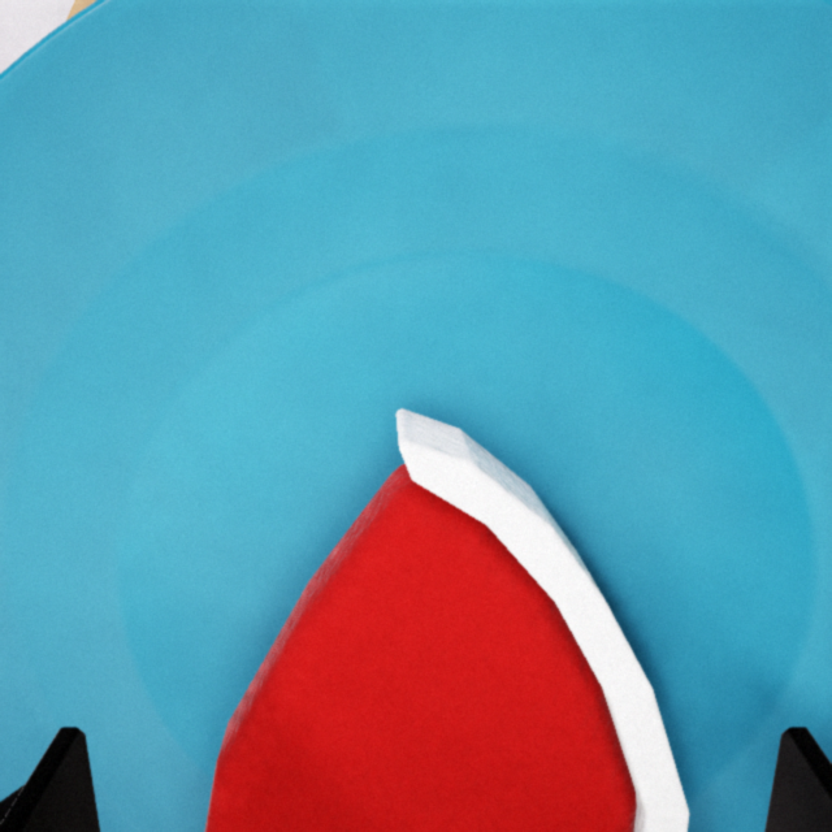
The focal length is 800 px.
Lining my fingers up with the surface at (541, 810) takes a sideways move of 0.9 in right.
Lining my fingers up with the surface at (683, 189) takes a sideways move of 1.8 in right.
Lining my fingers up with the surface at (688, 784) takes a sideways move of 2.4 in right.
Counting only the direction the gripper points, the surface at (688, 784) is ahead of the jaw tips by 2.1 in.
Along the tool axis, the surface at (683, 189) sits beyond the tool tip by 2.0 in.
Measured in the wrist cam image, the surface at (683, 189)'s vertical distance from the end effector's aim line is 2.9 in up.
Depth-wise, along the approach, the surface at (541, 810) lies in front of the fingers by 1.1 in.
